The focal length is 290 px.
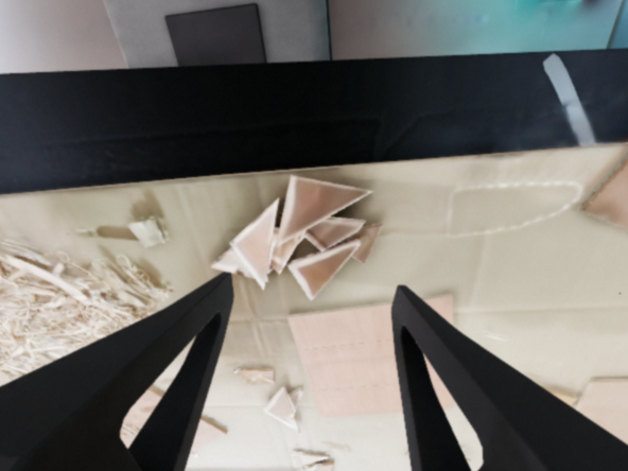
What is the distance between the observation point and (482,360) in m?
0.065

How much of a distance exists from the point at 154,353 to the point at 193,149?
0.435 ft

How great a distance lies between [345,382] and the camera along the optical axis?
0.255m

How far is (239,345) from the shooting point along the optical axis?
0.244 m

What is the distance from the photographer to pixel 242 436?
318 mm

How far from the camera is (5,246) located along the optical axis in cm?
20.5

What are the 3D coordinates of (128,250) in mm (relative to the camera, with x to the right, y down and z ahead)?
(-127, 11, 201)

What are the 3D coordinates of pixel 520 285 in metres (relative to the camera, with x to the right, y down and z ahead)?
(0.141, 0.035, 0.197)

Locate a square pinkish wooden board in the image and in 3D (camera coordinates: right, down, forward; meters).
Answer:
(336, 326), at (0.017, 0.069, 0.221)

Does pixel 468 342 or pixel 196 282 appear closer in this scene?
pixel 468 342

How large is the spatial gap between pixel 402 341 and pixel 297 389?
20.0 cm

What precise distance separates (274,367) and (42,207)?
20.4 cm

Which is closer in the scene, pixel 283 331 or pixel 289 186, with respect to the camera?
pixel 289 186

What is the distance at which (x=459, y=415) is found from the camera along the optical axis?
0.277m

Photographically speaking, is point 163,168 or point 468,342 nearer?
point 468,342

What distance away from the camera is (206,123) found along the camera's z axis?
160 millimetres

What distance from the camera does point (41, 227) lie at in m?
0.195

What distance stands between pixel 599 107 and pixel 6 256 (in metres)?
0.367
